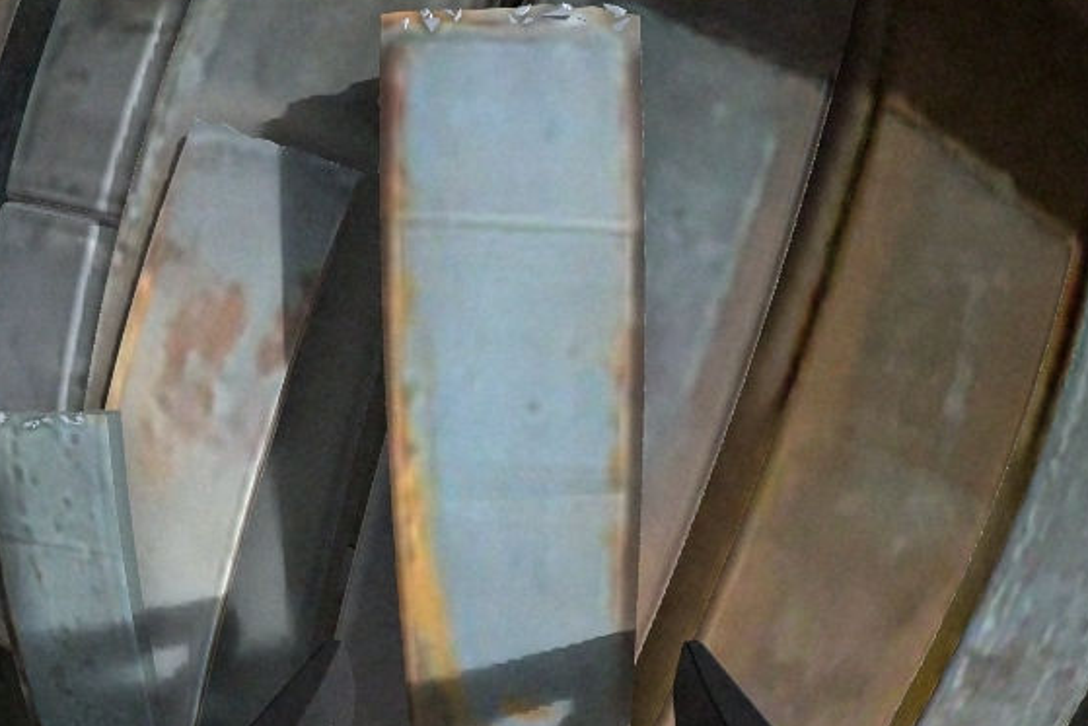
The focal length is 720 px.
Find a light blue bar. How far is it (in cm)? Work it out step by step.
Pixel: (532, 627)
Edges: (391, 508), (642, 508)
Span in pixels = 642 - 391 = 251 px
Real span ≈ 4.2 cm
Depth = focal length × real span / span in pixels = 720 × 4.2 / 251 = 12.0 cm
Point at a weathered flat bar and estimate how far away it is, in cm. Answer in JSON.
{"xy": [63, 567], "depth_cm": 14.7}
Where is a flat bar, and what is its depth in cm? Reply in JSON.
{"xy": [193, 394], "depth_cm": 14.5}
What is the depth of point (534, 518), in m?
0.122
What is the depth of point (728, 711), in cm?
9.5
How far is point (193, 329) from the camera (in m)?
0.142
